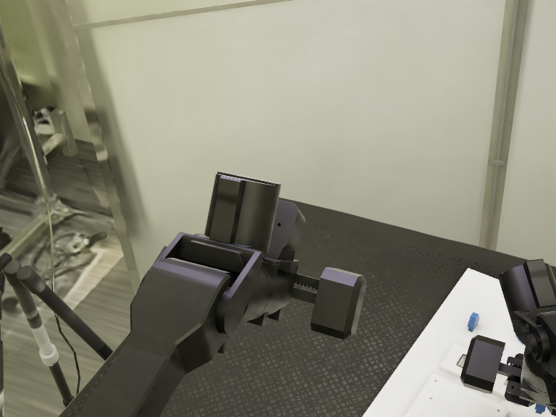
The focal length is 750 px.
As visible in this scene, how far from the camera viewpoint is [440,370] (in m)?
1.06

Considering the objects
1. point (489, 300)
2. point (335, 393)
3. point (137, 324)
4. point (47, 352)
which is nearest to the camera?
point (137, 324)

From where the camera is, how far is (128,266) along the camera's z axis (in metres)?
2.13

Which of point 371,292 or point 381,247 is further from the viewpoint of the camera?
point 381,247

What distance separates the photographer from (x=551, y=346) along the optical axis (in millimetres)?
704

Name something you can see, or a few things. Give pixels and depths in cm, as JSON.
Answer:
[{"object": "light stand", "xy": [31, 281], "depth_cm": 112.7}]

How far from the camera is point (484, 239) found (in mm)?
2214

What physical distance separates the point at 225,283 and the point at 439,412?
54.0 cm

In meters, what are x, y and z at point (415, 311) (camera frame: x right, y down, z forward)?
(0.210, 0.158, 1.154)

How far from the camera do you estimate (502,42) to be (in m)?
1.77

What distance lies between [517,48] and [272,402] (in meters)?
1.13

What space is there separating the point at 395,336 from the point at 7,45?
161.6 centimetres

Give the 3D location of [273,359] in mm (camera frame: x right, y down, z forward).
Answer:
(-7, 221, 1101)

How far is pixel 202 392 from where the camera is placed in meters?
1.06

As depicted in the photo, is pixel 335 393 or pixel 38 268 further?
pixel 38 268

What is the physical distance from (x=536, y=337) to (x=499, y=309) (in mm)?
430

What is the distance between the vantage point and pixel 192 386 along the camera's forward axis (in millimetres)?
1072

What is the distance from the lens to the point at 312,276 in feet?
4.03
